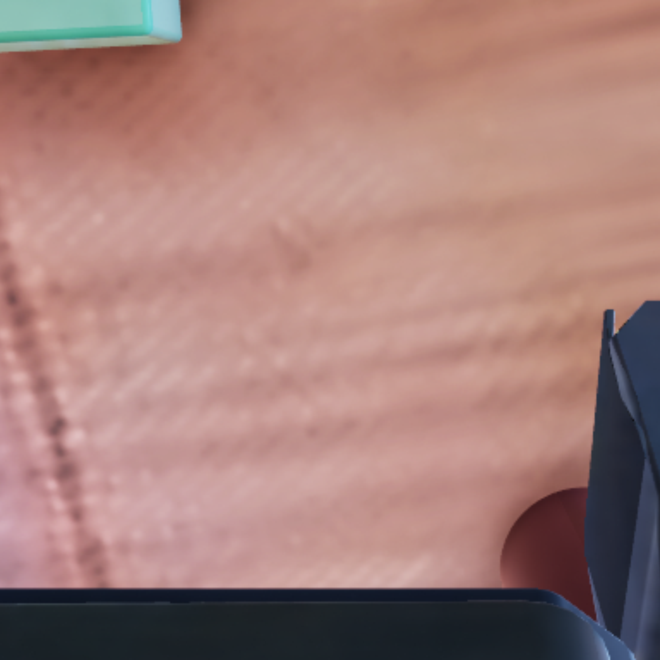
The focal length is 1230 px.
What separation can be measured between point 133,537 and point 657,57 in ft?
0.37

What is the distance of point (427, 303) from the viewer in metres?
0.20

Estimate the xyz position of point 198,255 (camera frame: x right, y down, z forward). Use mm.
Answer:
(-21, -12, 194)

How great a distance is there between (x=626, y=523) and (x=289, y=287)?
0.373 ft

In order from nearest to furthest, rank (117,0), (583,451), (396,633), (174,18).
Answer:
(396,633) < (117,0) < (174,18) < (583,451)

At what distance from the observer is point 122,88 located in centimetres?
18.9

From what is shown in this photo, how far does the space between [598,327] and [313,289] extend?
0.05m

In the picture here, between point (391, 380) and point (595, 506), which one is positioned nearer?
point (595, 506)

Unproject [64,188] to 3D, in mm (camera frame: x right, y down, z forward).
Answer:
(-41, -22, 193)

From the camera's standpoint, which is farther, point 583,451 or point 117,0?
point 583,451

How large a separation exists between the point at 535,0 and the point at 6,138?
0.08 meters

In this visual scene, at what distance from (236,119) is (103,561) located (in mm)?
76

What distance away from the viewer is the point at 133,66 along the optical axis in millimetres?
189

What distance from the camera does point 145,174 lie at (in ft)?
0.63

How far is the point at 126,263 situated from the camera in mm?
195

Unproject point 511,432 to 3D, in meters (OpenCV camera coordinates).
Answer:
(0.029, 0.017, 0.199)

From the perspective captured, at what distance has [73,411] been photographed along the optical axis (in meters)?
0.20

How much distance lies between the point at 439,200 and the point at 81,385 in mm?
64

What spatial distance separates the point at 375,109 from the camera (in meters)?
0.19

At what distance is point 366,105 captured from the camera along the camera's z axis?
0.19 metres

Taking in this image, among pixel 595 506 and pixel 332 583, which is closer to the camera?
pixel 595 506

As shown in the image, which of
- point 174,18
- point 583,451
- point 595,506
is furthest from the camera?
point 583,451

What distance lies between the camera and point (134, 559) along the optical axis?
0.20m
